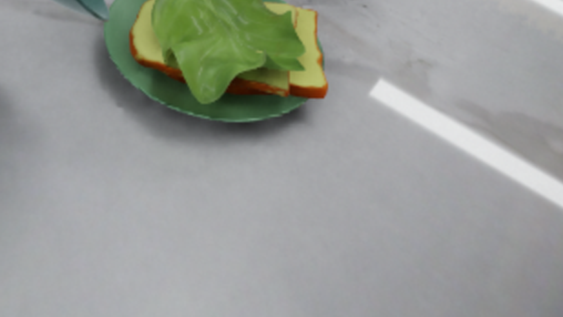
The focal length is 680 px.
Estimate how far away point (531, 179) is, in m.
0.56
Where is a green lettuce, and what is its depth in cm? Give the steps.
Position in the image: (225, 30)
Opposite edges: (158, 41), (264, 5)
Size in pixels = sqrt((264 - 158)**2 + (41 - 5)**2) = 112 px
Physical size ~ 9.1 cm
Depth = focal length * physical size / size in pixels = 680 * 9.1 / 112 = 55.2 cm
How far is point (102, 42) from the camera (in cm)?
53.8
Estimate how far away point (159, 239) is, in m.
0.42
